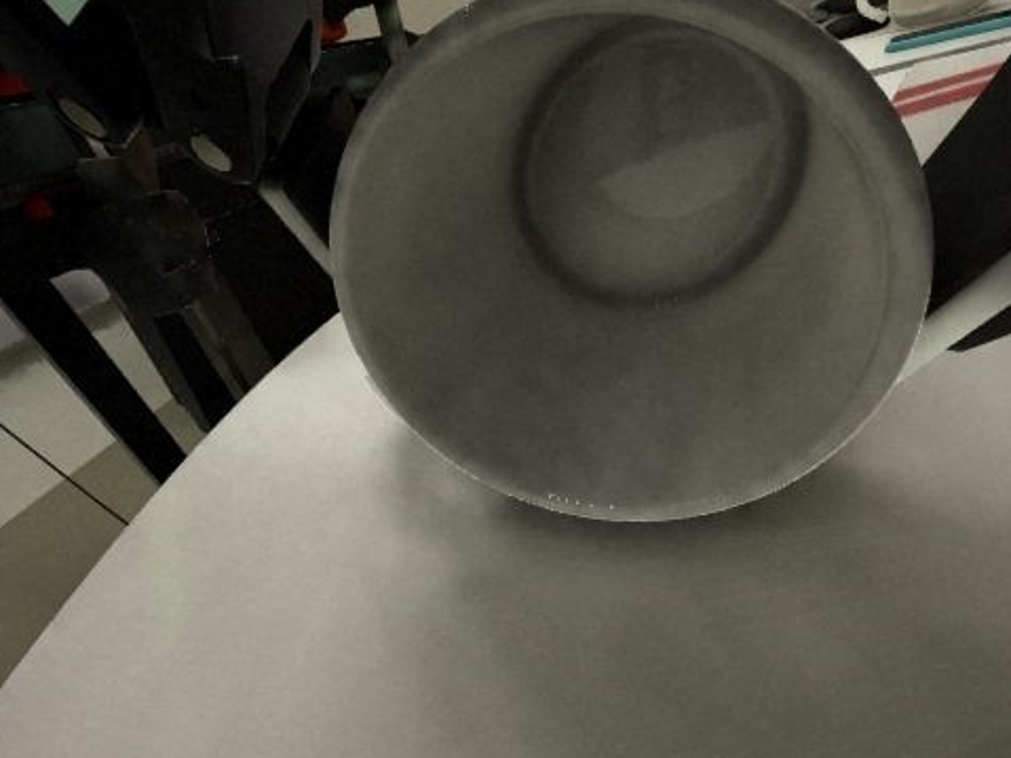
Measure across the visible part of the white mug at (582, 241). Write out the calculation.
Actual size ≈ 7.5 cm
Opposite edges: (329, 241), (934, 241)
Size in pixels = 934 - 329 = 605 px
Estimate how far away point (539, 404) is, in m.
0.11
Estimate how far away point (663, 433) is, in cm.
9.6
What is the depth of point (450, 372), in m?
0.11
